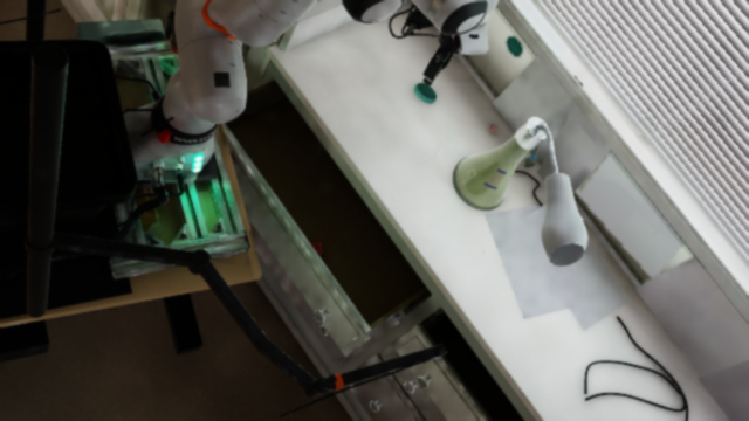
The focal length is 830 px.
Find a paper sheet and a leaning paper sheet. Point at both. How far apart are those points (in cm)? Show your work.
Paper sheet: pixel (536, 298), depth ≈ 188.9 cm
Leaning paper sheet: pixel (519, 97), depth ≈ 201.7 cm
Gap across the image ≈ 47.4 cm
Depth gap = 201.7 - 188.9 = 12.8 cm
Straight-line distance = √(gap across the image² + depth gap²) = √(47.4² + 12.8²) = 49.1 cm
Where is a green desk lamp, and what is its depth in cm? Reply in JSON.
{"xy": [565, 230], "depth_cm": 155.8}
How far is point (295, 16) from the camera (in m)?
1.32
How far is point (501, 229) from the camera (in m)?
1.94
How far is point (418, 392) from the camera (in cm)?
212.8
